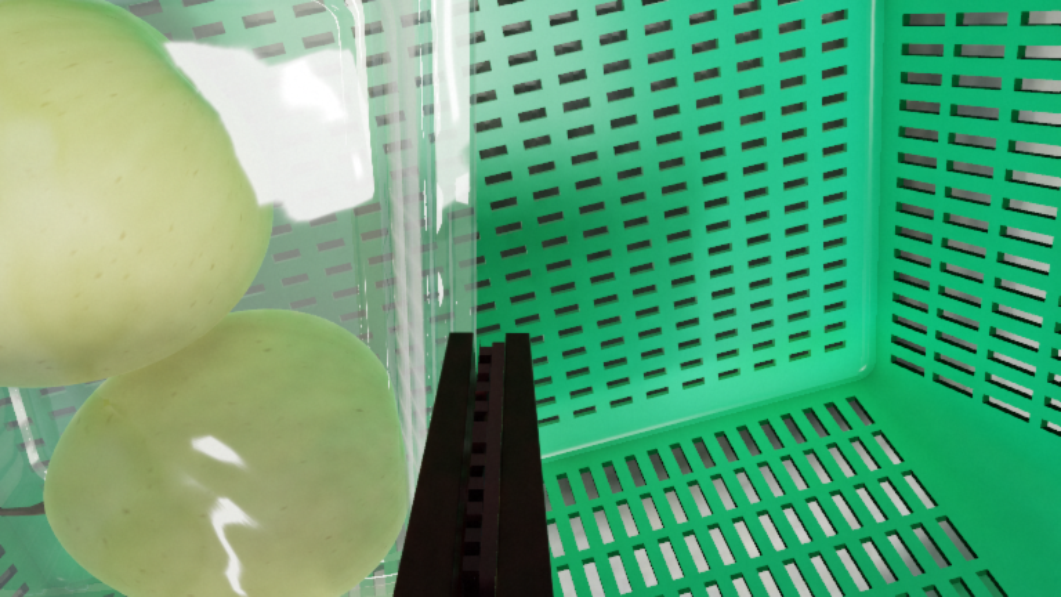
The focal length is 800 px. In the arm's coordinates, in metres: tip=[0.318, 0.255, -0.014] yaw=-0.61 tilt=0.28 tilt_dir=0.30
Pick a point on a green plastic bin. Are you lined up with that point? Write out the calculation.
Green plastic bin: pixel (1010, 480)
Going straight down, the gripper lands at: (464, 276)
Gap right in the image ≈ 0.143 m
Gap up in the image ≈ -0.066 m
Image right, in the arm's axes = (cos(yaw), sin(yaw)) = (cos(-0.61), sin(-0.61)) = (0.820, -0.573)
Image up, in the arm's axes = (-sin(yaw), cos(yaw)) = (0.573, 0.820)
Move = gap right · image right + gap up · image up = 0.143 · (0.820, -0.573) + (-0.066) · (0.573, 0.820) = (0.079, -0.136) m
Goal = tip + move = (0.318, 0.255) + (0.079, -0.136) = (0.397, 0.119) m
Length of the move = √(0.079² + (-0.136)²) = 0.157 m
Lined up (within 0.02 m)? 0.157 ≥ 0.02, so no
